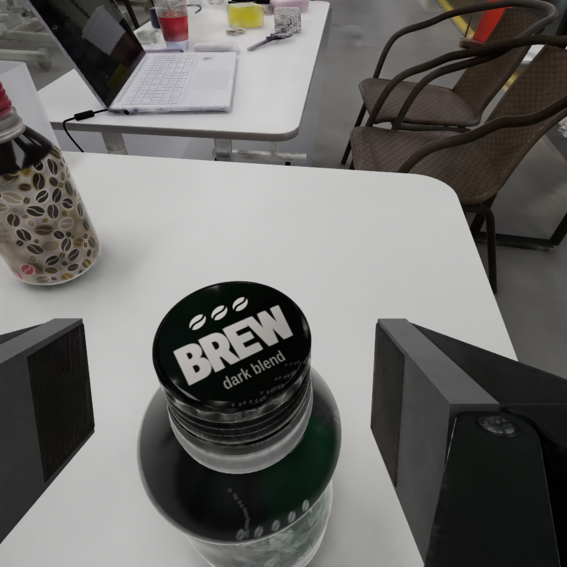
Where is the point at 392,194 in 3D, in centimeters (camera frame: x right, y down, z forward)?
(10.7, -8.8, 37.1)

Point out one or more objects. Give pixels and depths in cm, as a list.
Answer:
- chair (544,91): 105.3 cm
- laptop (84,45): 73.2 cm
- yellow box (247,17): 119.9 cm

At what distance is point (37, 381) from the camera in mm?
66

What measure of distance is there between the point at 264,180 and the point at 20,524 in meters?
0.320

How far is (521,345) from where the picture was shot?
119.2cm

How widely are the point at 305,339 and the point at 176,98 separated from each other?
0.829m

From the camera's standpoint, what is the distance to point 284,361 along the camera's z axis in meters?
0.079

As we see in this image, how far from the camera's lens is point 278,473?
0.313ft

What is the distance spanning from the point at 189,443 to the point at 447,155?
52.92 inches

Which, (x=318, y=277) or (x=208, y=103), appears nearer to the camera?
(x=318, y=277)

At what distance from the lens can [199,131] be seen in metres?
0.715

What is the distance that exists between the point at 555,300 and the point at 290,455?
1.548 m

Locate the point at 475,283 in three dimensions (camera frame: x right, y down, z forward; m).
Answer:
(0.145, 0.000, 0.285)

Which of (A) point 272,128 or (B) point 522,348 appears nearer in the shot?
(A) point 272,128

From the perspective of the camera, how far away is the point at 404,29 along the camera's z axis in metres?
1.560

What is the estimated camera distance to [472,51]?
3.866 ft

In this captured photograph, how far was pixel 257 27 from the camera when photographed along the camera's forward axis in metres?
1.235

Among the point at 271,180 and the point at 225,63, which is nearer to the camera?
the point at 271,180
